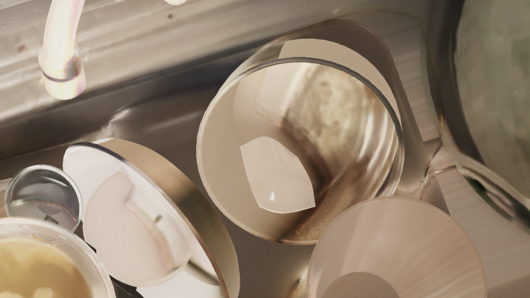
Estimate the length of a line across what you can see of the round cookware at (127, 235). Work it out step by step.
Actual span ≈ 10.6 cm
Edge pixels: (91, 195), (168, 281)
Apparent span = √((168 - 91)² + (281 - 195)²) = 115 px
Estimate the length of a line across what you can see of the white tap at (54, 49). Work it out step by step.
Actual span ≈ 2.2 cm
Edge pixels: (39, 50), (79, 49)
Apparent span = √((79 - 39)² + (50 - 49)²) = 40 px
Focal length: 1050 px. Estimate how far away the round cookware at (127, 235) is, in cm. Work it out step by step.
Distance = focal length · actual span / apparent span = 1050 · 10.6 / 115 = 96.8 cm
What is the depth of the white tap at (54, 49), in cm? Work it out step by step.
Distance = focal length · actual span / apparent span = 1050 · 2.2 / 40 = 57.8 cm
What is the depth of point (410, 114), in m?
0.95
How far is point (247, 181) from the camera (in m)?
0.98
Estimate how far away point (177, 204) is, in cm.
84.1
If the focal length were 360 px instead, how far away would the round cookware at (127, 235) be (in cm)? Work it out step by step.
Distance = focal length · actual span / apparent span = 360 · 10.6 / 115 = 33.2 cm
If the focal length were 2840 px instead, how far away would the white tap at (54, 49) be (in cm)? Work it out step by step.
Distance = focal length · actual span / apparent span = 2840 · 2.2 / 40 = 156.2 cm
